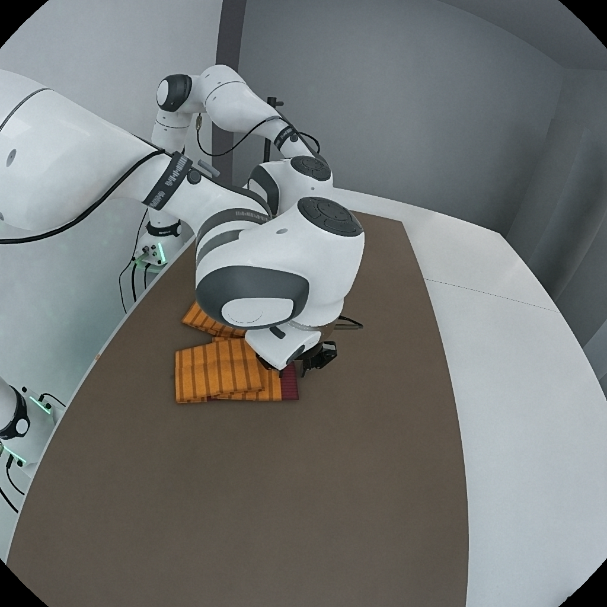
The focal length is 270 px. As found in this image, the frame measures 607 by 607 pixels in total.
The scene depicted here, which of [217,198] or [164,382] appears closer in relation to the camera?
[217,198]

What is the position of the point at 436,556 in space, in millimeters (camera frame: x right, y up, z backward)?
(217, -414, -269)

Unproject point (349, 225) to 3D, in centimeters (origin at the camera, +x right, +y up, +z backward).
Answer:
(4.3, 7.2, -24.4)

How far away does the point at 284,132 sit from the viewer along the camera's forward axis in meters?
0.504

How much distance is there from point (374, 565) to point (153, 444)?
1.349 ft

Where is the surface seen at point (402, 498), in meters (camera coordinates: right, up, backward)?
(0.165, -0.327, -0.356)

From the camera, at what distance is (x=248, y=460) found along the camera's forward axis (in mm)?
388

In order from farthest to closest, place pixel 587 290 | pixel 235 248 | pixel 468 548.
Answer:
pixel 587 290, pixel 468 548, pixel 235 248

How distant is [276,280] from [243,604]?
44.8 cm

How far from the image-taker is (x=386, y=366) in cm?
57.0

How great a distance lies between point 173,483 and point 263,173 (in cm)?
54.4

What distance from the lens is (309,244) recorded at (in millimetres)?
237

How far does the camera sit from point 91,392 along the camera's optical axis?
41.2 cm

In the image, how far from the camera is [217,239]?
0.833 ft

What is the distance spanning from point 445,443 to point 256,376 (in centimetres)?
39.5

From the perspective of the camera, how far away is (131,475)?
0.323 metres

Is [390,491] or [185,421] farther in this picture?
[185,421]

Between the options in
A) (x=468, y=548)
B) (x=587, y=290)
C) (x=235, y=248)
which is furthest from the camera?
(x=587, y=290)

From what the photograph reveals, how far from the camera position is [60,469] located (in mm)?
282

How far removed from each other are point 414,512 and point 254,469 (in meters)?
0.280

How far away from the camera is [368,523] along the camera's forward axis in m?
0.324

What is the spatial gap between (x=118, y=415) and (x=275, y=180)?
20.20 inches
